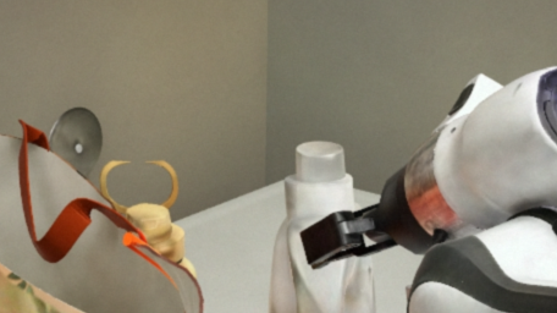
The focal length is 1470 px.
(1) Can you tell if the spot at [380, 54] is more than 0.99 m away from the camera?
(a) Yes
(b) No
Solution: (a)
(2) Can you tell how far the spot at [119, 148] is from the camera?
(a) 3.03 m
(b) 2.17 m
Solution: (b)
(3) I'd like the distance from the camera to the spot at [174, 43].
(a) 3.81 m
(b) 2.23 m
Solution: (b)
(4) Not the pixel distance, the real one: how far is the spot at [110, 253] from the spot at [175, 7]?
(a) 1.66 m
(b) 0.98 m
Solution: (b)
(5) The spot at [395, 12] is less than 5.4 m from camera, true?
(a) Yes
(b) No
Solution: (a)
